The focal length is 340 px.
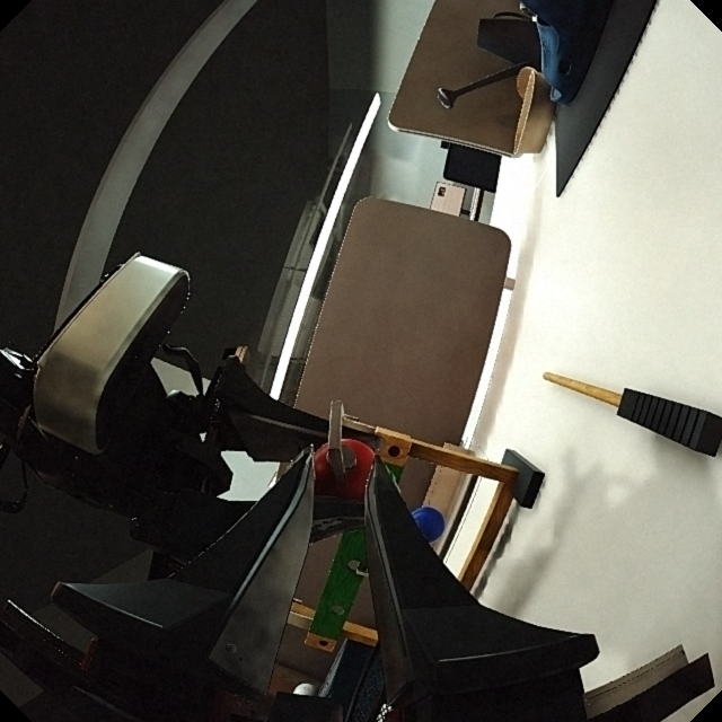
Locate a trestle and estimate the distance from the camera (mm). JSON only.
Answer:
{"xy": [521, 481], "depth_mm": 266}

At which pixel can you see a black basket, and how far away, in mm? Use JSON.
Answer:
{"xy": [376, 707], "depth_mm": 98}

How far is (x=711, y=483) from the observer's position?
0.075 metres

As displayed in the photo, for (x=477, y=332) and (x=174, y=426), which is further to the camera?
(x=477, y=332)

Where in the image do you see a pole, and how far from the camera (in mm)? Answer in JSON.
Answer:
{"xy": [641, 407], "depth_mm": 126}

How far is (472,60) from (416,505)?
1.082 m

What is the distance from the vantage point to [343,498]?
0.130m

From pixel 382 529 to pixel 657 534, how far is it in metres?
0.138

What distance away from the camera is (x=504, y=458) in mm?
336

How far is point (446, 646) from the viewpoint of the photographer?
0.035 m

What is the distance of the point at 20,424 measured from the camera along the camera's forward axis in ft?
0.398

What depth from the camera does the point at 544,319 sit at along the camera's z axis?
0.367m

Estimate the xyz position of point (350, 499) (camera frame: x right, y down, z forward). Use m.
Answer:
(-0.004, 0.057, 0.131)

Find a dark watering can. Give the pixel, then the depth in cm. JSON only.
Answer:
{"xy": [524, 41], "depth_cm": 42.8}

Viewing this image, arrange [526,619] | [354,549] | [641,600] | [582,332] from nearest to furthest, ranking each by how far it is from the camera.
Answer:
[641,600]
[526,619]
[582,332]
[354,549]

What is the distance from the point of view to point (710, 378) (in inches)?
3.60

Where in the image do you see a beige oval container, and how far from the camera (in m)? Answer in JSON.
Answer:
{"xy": [539, 120], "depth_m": 0.432}

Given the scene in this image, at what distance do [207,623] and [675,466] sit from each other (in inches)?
7.15

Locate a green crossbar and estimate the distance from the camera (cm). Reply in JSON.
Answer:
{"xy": [331, 625], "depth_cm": 27.3}

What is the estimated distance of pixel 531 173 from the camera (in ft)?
1.907

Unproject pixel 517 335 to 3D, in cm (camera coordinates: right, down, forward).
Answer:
(24.2, -3.9, 48.1)

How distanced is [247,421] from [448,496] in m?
0.496

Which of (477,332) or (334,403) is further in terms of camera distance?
(477,332)
